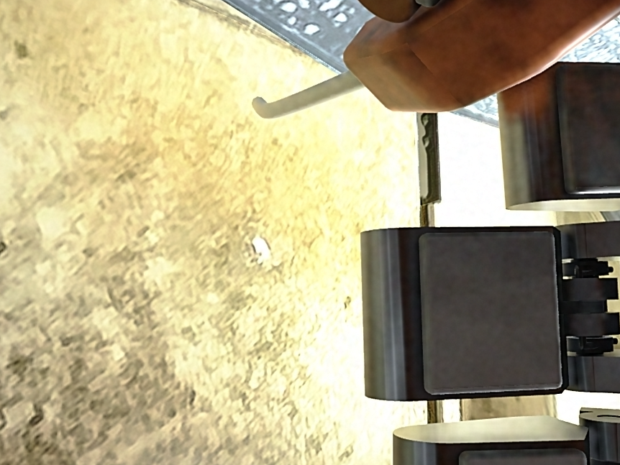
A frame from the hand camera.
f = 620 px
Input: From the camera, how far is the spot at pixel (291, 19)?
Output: The spot at pixel (291, 19) sits about 47.4 cm away.
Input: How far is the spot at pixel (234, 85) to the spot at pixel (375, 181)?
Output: 20.1 cm or so.
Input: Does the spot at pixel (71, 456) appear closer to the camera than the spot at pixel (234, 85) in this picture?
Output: Yes
